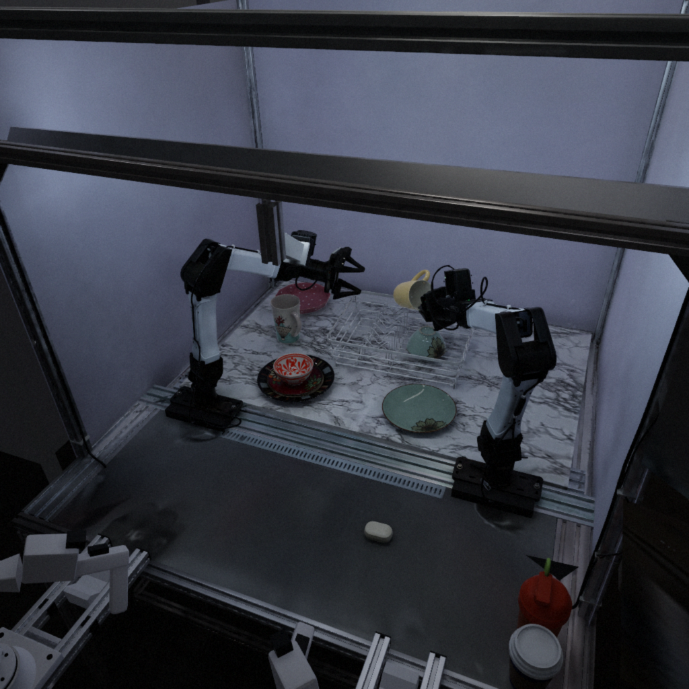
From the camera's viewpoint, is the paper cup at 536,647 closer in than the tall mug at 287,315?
Yes
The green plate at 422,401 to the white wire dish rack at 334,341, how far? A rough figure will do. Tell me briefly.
Roughly 0.3 meters.
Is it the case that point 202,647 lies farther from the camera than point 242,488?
Yes
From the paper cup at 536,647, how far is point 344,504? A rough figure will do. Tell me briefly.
That's roughly 0.5 meters.
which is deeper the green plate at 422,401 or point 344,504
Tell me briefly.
Probably the green plate at 422,401.
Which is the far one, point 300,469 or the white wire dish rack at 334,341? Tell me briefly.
The white wire dish rack at 334,341 is farther.
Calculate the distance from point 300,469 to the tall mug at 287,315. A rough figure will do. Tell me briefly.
Around 0.6 meters.
